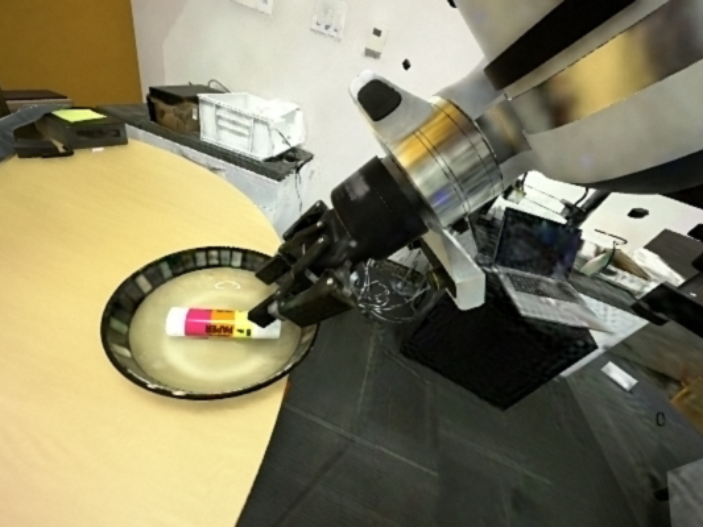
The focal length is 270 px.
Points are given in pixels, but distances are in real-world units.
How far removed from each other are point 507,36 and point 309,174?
5.197 ft

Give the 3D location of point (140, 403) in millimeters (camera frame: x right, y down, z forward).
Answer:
(-192, 126, 223)

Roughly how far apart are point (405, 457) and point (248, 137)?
4.659 feet

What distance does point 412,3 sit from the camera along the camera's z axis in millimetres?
1152

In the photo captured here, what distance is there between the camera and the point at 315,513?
2.489 feet

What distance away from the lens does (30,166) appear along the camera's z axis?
0.416 m

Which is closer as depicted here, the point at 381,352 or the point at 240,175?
the point at 240,175

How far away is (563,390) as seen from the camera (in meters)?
1.531

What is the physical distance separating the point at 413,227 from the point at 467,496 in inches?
45.61

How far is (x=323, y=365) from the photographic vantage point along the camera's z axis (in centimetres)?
113.6

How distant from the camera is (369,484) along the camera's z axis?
864 mm

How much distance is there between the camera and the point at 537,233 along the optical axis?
112.8 cm

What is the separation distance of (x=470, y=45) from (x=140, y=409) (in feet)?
5.231

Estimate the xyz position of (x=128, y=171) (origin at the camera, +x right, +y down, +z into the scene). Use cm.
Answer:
(-45.7, -18.6, 50.0)

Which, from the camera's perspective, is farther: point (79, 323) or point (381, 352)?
point (381, 352)

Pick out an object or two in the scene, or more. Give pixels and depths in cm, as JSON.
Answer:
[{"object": "white bin", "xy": [248, 125], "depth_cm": 111.6}, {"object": "glue stick", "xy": [197, 324], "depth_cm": 25.9}, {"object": "laptop", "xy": [542, 249], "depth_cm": 114.2}]

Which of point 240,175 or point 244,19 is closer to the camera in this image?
point 240,175

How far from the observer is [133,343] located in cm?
22.8
